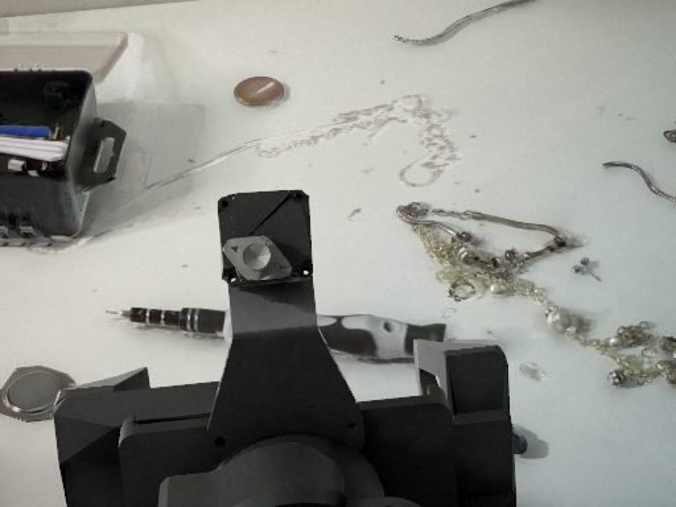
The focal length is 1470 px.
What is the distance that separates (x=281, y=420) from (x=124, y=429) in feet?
0.161

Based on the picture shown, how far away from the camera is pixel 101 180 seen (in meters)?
0.727

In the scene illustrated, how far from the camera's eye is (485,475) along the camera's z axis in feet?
1.578

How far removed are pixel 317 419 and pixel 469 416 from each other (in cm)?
6.1

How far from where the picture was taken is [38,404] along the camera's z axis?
25.40 inches

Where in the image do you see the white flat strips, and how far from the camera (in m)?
(33, 144), 0.718 m

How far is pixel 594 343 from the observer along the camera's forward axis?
666 mm

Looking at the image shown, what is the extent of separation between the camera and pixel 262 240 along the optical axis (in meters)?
0.402

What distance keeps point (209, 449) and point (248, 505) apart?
47mm

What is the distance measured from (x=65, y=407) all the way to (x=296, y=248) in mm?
102

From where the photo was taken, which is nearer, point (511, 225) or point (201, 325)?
point (201, 325)

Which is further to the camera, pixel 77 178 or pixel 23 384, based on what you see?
pixel 77 178

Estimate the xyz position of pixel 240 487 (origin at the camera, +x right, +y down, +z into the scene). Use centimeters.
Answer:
(-2.7, 6.5, 40.6)

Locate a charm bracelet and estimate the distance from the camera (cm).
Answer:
(460, 244), 70.8 cm

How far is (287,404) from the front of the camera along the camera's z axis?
43.8 centimetres

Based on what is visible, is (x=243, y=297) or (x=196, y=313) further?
(x=196, y=313)

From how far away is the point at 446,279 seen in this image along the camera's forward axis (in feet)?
2.297

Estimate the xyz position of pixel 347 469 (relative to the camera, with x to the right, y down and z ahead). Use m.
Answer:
(0.003, 0.063, 0.431)

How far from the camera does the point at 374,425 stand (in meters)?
0.446

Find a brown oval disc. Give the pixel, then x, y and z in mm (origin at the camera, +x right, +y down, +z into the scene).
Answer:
(267,90), at (-40, -91, 821)
